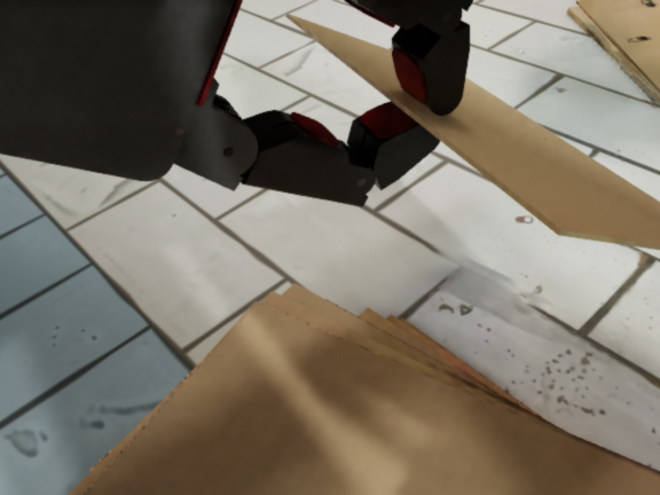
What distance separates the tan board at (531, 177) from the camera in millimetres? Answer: About 344 mm from the camera.
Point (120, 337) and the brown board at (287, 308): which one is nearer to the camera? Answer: The brown board at (287, 308) is in front.
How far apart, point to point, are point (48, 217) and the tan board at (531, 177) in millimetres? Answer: Approximately 619 mm.
